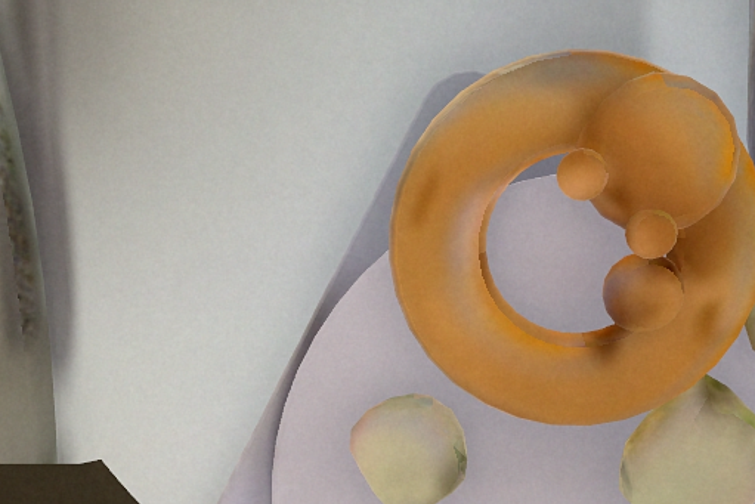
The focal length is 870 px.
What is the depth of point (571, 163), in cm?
13.0
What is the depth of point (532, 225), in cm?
15.7
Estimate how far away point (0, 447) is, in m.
0.177
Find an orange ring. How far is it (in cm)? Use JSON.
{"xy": [677, 318], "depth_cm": 14.3}
